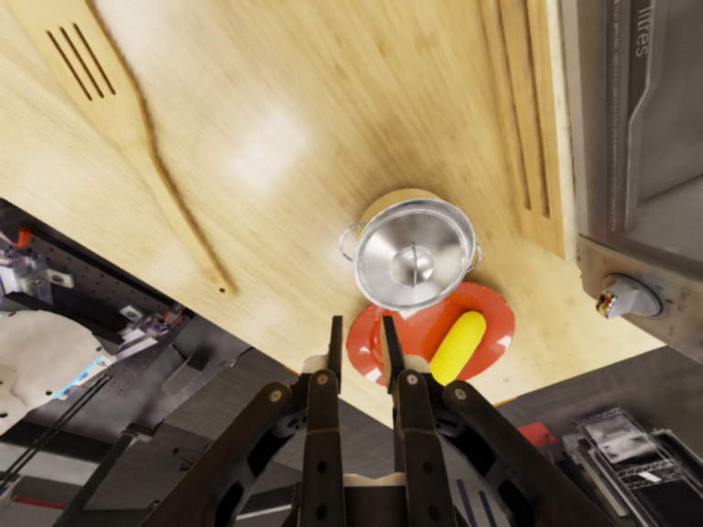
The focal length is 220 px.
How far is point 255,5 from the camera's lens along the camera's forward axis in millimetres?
167

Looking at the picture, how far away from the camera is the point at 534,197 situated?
8.32 inches

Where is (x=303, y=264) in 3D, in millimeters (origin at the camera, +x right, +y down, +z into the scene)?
(-64, 2, 290)

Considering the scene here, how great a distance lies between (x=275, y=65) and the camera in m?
0.185

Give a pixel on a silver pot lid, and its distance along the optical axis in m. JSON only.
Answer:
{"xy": [411, 262], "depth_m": 0.223}

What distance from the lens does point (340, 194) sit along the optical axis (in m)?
0.242

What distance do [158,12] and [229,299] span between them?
29.5 centimetres

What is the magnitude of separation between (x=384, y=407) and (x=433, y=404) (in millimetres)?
483

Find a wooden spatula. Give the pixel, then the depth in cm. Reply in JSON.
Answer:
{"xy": [58, 22], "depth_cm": 16.7}

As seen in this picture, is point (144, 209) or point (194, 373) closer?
point (144, 209)

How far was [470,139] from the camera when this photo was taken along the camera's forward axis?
8.45 inches

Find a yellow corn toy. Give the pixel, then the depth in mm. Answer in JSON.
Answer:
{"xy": [456, 350], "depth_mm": 322}

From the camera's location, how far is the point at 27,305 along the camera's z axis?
0.358m

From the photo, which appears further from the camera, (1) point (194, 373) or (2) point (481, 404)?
(1) point (194, 373)

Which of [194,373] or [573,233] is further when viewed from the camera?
[194,373]

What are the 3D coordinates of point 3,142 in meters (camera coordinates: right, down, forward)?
(-0.346, -0.120, 0.215)

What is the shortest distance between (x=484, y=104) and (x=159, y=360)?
0.800m

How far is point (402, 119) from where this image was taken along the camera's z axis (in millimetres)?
206

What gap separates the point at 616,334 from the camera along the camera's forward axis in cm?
36.4

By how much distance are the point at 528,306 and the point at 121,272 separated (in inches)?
27.98
